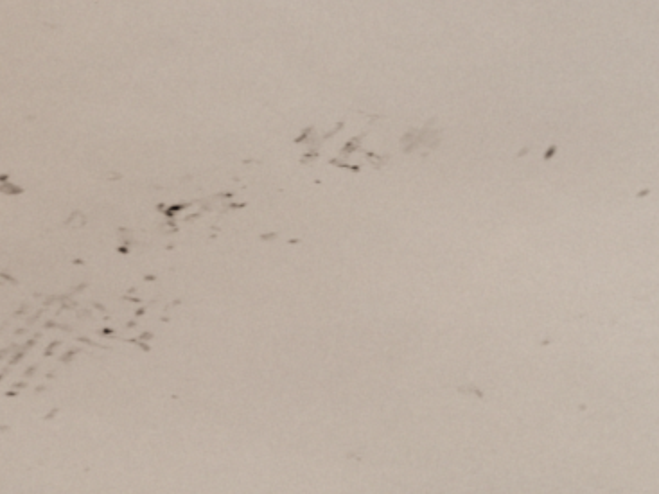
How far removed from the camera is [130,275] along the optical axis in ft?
3.670

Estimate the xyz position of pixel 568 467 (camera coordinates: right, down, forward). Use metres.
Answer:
(0.043, 0.040, 1.063)

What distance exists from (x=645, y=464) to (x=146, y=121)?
15.3 cm

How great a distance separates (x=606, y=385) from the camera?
1.086 metres

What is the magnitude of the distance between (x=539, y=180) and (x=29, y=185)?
9.9 centimetres

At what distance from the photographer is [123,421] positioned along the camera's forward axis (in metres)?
1.077

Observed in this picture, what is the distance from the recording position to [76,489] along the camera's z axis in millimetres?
1058

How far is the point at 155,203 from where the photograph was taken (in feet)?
3.742

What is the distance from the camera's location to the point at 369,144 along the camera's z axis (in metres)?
1.159

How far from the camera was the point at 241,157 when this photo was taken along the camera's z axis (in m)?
1.155

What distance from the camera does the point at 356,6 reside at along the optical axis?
1.205 metres

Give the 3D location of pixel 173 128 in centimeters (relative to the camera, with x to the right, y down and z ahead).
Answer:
(-3.1, -2.3, 116.5)

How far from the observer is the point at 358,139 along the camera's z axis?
1.161 meters

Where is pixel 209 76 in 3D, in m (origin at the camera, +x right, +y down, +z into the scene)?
(-0.024, -0.034, 1.182)
